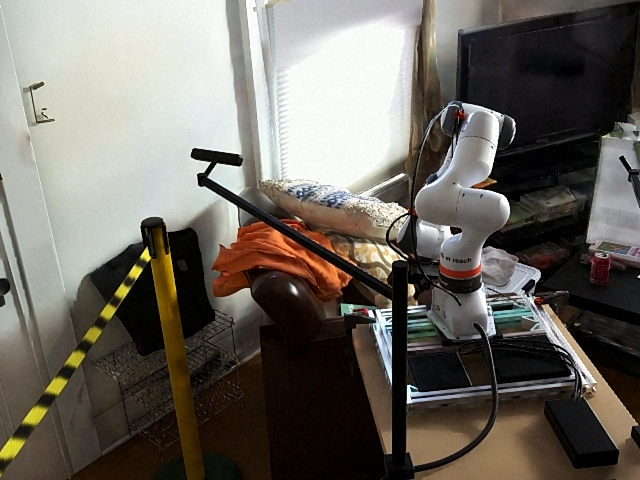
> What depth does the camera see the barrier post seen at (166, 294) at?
246 centimeters
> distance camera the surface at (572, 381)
200 centimeters
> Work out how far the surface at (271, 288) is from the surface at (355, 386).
46 centimeters
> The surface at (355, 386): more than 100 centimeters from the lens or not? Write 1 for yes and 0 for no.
1
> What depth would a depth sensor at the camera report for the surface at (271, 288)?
240 centimeters
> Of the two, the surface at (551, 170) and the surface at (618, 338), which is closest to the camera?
the surface at (618, 338)
